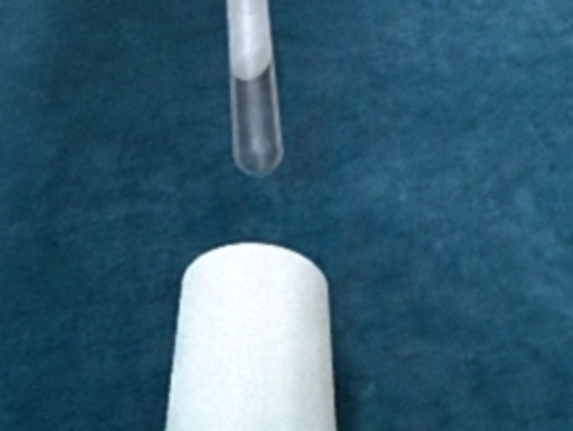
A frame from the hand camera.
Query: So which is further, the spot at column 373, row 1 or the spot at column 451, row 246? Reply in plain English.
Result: The spot at column 373, row 1 lies farther out.
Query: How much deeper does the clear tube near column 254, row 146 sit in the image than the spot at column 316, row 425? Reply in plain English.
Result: It's 10cm farther away.
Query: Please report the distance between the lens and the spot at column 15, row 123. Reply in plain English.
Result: It's 37cm away.
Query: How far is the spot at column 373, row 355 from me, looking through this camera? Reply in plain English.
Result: Estimated at 29cm.
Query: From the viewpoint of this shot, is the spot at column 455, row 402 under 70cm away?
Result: yes
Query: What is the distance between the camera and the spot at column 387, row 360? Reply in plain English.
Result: 29cm or so.
